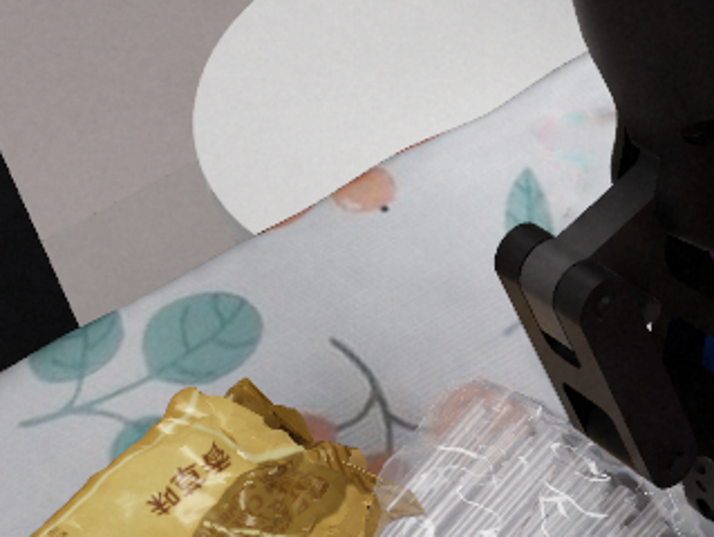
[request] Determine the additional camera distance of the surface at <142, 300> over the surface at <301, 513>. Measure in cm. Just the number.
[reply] 10.7
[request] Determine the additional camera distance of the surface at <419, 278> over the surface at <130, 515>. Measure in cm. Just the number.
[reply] 8.7
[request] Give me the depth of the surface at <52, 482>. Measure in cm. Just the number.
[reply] 52.3
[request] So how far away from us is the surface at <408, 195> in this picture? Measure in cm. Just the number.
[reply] 56.6
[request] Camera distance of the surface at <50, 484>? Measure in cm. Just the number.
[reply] 52.2
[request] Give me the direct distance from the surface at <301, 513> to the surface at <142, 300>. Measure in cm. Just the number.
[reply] 12.7
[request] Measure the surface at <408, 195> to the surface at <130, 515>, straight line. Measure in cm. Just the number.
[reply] 15.0
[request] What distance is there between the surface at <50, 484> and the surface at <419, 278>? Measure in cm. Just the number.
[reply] 11.8
